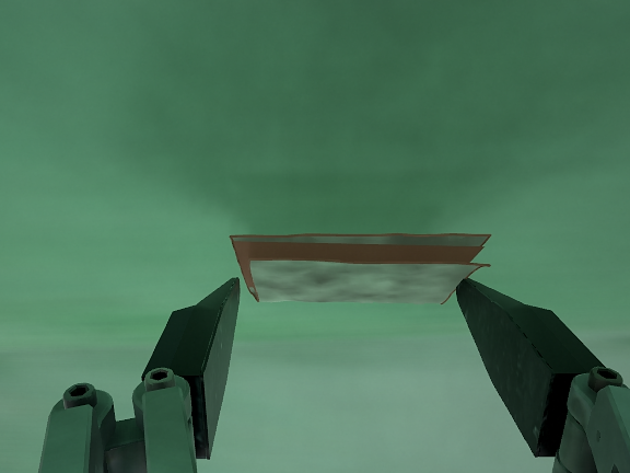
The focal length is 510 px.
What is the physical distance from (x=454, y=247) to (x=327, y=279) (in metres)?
0.04

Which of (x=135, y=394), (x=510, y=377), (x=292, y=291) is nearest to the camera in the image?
(x=135, y=394)

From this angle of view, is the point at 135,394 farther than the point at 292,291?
No

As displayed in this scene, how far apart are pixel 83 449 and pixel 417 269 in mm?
97

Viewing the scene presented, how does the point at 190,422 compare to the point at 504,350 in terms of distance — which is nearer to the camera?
the point at 190,422

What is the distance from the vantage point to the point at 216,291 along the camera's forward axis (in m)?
0.14

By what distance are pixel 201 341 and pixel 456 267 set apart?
0.07 m

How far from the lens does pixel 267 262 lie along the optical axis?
13.7cm

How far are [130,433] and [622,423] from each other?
0.258 ft

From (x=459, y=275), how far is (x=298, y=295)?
0.05m

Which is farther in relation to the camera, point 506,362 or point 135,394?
point 506,362

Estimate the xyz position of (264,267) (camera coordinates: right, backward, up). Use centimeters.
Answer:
(-1.4, -14.4, -0.9)

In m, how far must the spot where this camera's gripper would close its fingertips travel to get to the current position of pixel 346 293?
0.009

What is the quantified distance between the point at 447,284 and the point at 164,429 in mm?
107

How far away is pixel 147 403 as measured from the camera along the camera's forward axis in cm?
7.7

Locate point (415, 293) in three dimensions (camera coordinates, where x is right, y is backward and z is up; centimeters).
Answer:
(3.2, -16.7, -1.9)

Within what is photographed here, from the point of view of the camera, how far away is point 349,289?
164 millimetres

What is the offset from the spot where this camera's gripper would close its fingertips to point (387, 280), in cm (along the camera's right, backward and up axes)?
(1.2, 0.5, 0.1)

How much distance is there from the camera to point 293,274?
0.482 feet

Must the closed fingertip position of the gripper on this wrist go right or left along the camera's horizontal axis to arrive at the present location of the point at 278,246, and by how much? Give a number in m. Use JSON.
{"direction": "left", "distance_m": 0.020}

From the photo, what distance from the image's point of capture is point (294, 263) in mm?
138

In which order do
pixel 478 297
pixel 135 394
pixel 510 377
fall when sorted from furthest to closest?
1. pixel 478 297
2. pixel 510 377
3. pixel 135 394

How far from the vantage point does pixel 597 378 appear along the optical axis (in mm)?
92

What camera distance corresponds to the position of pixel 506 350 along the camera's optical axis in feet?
0.40

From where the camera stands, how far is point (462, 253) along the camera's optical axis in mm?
140

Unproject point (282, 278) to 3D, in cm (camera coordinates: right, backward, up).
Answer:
(-1.0, -15.3, -1.3)
